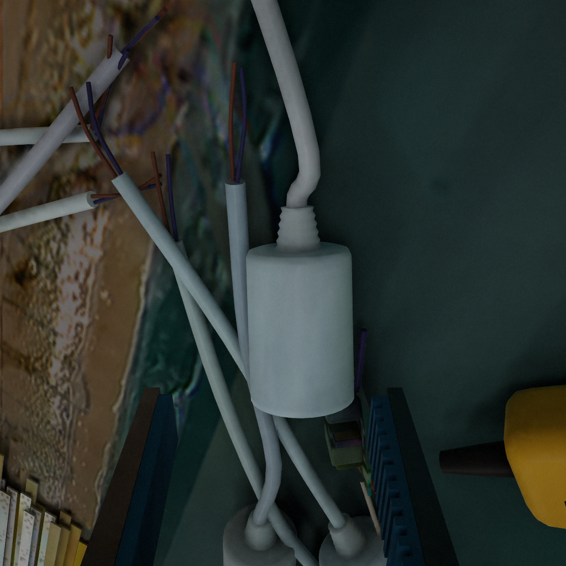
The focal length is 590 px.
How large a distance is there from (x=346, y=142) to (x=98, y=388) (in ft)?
0.479

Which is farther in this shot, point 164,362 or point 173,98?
point 164,362

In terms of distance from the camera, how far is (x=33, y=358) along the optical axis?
0.238 m

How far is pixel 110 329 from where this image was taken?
0.212 metres

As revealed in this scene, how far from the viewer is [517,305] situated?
15.2 cm

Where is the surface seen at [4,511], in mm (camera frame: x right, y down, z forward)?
(-144, 118, 303)

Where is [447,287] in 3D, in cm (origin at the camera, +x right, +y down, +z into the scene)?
(4.4, 0.1, 15.6)

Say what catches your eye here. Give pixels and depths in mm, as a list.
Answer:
- white socket (284, 372): 143 mm
- white led strip (27, 520): 299 mm

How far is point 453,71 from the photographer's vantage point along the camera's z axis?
12.9 centimetres

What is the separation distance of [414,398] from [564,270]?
60 millimetres

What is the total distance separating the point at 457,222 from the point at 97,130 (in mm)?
94

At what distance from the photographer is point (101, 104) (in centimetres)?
15.9

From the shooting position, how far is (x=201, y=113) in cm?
15.6

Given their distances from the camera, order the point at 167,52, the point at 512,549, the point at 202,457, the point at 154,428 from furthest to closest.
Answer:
1. the point at 202,457
2. the point at 512,549
3. the point at 167,52
4. the point at 154,428

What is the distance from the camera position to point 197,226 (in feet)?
0.574

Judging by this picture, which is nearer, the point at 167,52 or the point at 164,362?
the point at 167,52

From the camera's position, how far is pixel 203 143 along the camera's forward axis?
0.160 meters

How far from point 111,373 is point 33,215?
0.072m
